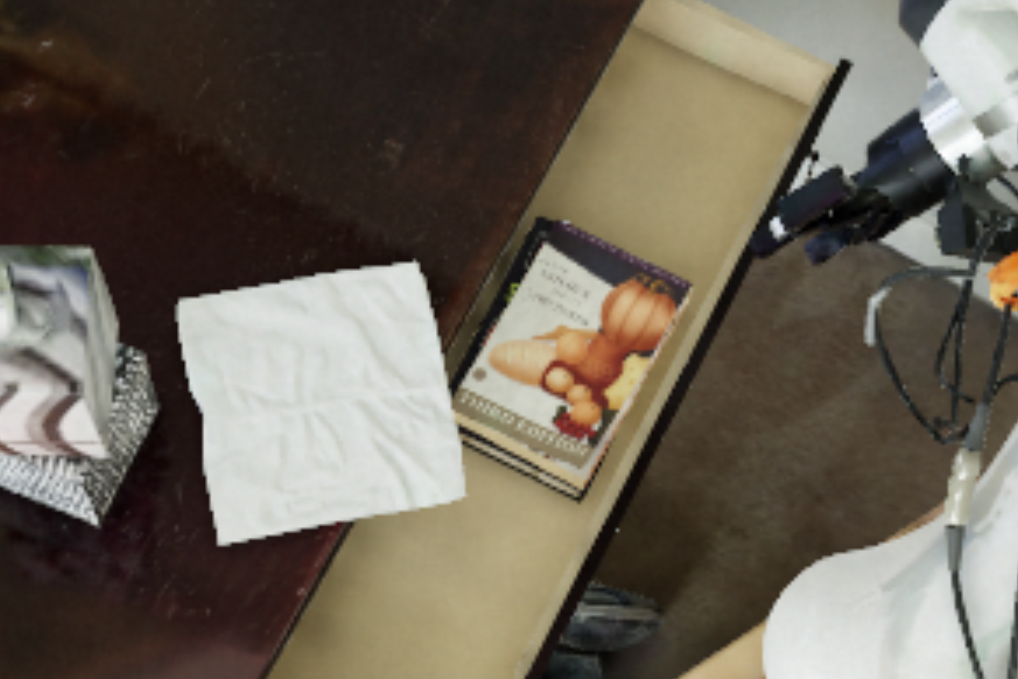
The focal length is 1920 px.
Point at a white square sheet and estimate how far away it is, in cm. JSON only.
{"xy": [330, 414], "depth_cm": 154.2}
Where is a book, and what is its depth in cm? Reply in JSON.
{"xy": [536, 383], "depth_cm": 162.7}
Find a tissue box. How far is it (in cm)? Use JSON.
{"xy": [12, 372], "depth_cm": 127.1}
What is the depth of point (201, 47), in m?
1.629
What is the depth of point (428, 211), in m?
1.600
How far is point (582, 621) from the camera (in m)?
2.231
